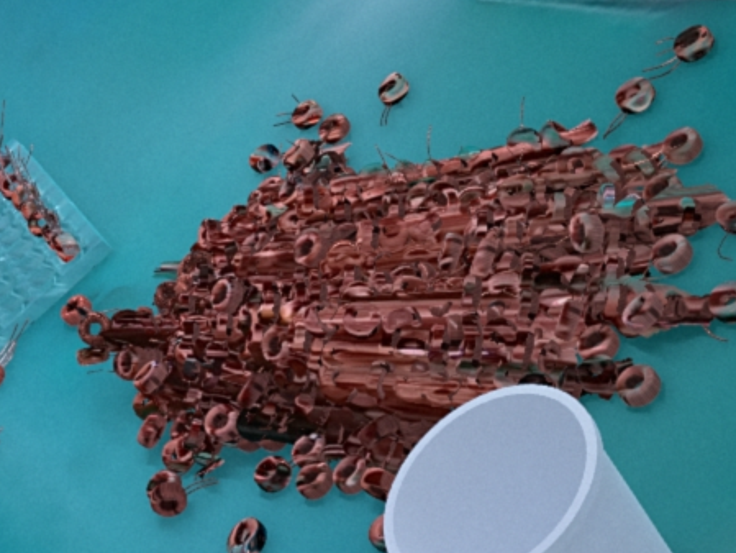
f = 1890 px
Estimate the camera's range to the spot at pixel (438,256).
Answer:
1.33 m
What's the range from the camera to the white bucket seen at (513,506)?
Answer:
1.09 m
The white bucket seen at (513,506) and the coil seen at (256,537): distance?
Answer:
0.25 m
